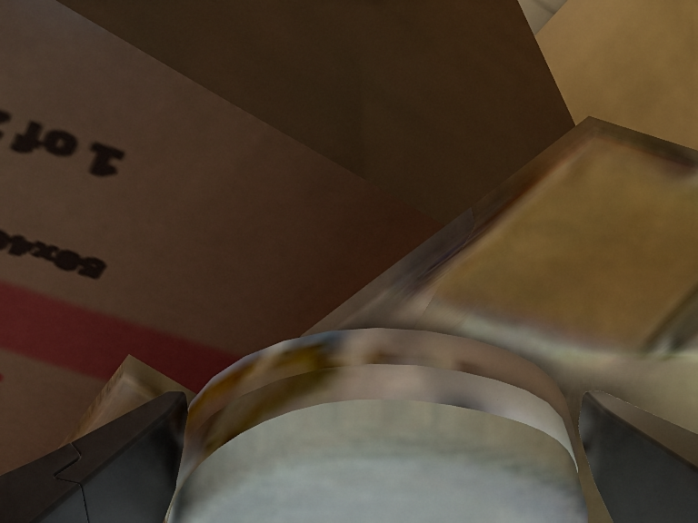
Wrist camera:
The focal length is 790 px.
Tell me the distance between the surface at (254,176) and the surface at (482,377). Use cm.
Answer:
11.7
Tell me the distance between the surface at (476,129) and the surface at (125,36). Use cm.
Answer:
17.1
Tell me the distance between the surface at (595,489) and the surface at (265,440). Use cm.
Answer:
9.8
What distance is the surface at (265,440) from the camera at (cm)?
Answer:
14.3
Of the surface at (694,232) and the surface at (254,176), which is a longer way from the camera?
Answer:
surface at (254,176)
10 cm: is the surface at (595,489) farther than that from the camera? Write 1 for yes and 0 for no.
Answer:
1
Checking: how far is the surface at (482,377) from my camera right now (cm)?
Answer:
15.6
